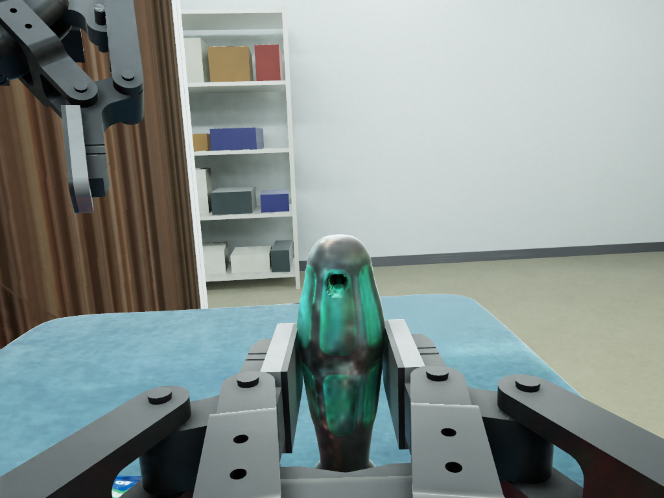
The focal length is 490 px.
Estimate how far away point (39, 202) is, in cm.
101.6
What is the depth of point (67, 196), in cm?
105.0
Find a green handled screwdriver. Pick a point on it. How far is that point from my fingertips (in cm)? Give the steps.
Where the fingertips would meet: pixel (342, 359), depth ≈ 15.0 cm
Green handled screwdriver: pixel (338, 332), depth ≈ 13.6 cm
Forward = object depth - fingertip depth = 13.6 - 15.0 = -1.4 cm
Right of the fingertips ≈ -0.1 cm
Down from the fingertips ≈ -1.0 cm
Distance = √(forward² + right² + down²) = √((-1.4)² + (-0.1)² + (-1.0)²) = 1.7 cm
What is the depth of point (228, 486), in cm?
6.9
